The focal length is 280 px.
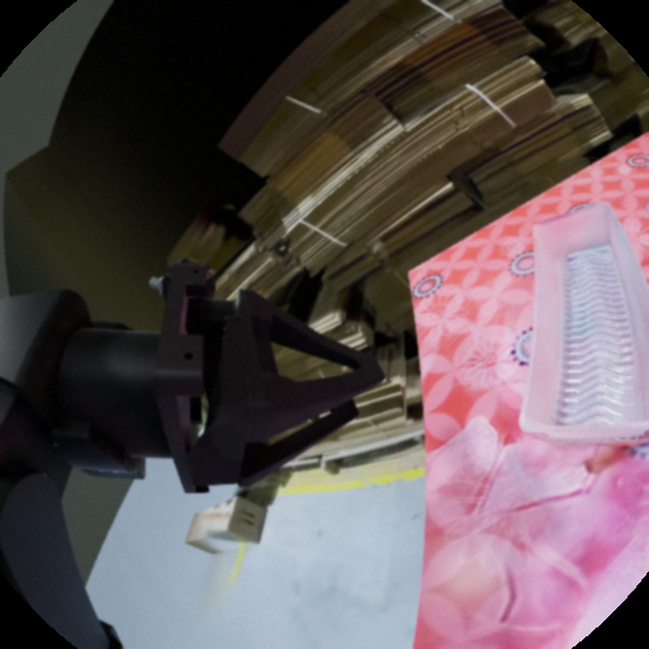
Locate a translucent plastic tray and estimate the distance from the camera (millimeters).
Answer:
(592, 374), 161 millimeters

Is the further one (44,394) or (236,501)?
(236,501)

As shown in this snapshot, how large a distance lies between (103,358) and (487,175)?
0.752 m

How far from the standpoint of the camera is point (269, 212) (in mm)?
722

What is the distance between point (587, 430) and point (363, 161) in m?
0.655

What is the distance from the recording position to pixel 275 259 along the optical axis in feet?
2.461

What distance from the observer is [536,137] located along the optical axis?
43.2cm

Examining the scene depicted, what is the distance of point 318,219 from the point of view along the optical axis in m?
0.670

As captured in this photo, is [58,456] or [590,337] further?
[590,337]

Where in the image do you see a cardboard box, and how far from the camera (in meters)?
[238,520], 1.204 meters

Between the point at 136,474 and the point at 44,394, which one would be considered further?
the point at 136,474

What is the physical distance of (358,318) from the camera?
2.914 ft

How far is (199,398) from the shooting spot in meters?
0.163

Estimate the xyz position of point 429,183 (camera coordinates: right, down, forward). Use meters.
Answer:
(0.239, -0.323, 0.556)

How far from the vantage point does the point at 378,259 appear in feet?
2.340

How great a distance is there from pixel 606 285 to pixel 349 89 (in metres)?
0.617

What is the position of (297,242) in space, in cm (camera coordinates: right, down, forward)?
(-7.2, -21.6, 71.8)

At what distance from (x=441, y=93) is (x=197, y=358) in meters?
0.732

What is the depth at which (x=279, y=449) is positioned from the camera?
0.420 ft
